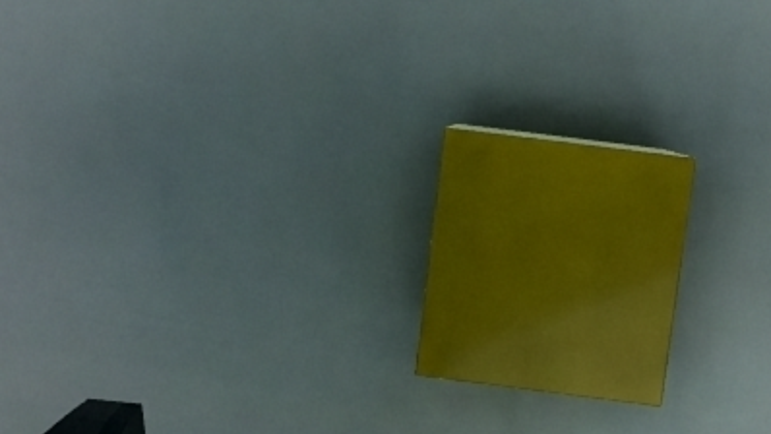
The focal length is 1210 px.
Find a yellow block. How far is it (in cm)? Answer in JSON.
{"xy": [576, 314], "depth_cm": 19.2}
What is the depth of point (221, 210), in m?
0.234
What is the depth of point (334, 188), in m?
0.232
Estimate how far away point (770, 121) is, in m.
0.228
